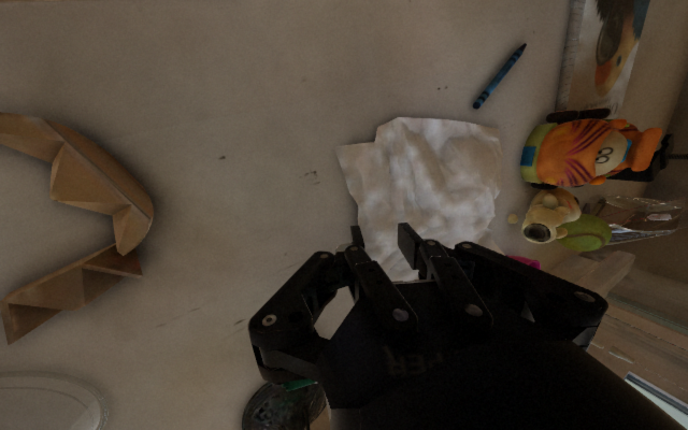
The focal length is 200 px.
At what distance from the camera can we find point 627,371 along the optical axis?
0.30m

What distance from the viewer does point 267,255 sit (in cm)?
16.7

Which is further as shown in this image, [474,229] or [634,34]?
[634,34]

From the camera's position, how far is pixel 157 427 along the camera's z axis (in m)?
0.17

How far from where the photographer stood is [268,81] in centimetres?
13.5

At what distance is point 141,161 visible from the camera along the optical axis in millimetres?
121

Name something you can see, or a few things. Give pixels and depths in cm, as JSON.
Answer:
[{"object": "brown faceted block", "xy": [103, 177], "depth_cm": 9.9}, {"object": "blue crayon", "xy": [496, 83], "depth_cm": 20.6}, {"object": "cream toy rabbit", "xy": [544, 219], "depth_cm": 25.7}, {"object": "brown angular strip", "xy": [16, 318], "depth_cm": 10.3}, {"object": "orange toy car", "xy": [588, 154], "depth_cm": 22.7}]

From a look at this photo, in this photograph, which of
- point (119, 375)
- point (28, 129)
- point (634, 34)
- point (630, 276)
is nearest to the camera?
point (28, 129)

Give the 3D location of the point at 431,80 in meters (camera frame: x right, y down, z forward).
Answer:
(0.080, -0.123, 0.185)

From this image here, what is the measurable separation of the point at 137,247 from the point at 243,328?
10.1 cm

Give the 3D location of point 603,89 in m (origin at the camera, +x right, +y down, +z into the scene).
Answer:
(0.363, -0.175, 0.284)

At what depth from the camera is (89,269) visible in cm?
10.8

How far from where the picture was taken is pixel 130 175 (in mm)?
119

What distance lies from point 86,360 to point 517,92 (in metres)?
0.46

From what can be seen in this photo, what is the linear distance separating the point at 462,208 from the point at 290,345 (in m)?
0.21

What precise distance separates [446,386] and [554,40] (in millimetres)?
381

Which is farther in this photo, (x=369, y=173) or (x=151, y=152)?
(x=369, y=173)

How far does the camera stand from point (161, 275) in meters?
0.14
